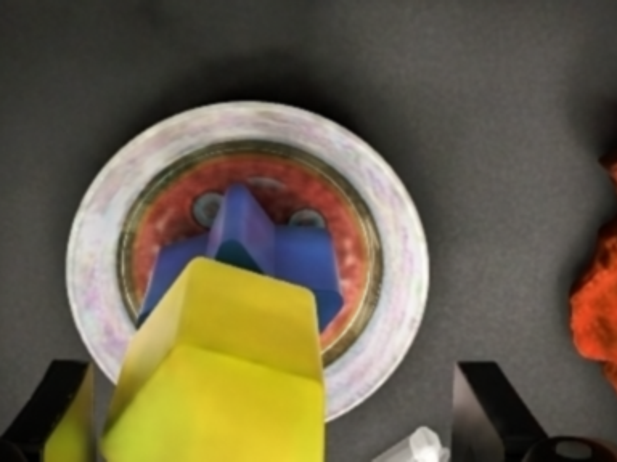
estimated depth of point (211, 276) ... 18.9 centimeters.
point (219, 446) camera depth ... 16.7 centimeters.
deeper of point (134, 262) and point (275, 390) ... Point (134, 262).
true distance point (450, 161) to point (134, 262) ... 8.2 centimeters.
